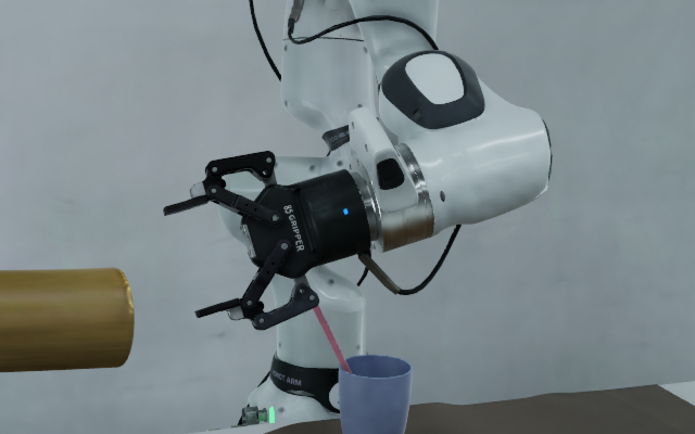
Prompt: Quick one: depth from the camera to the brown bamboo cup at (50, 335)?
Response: 1.09m

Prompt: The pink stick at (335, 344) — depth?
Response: 1.48m

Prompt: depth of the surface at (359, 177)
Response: 1.23m

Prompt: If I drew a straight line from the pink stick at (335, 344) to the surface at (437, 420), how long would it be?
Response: 0.23m

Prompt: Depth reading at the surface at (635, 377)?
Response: 2.52m

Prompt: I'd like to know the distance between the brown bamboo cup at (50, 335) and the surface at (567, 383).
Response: 1.52m

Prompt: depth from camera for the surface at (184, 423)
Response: 2.23m

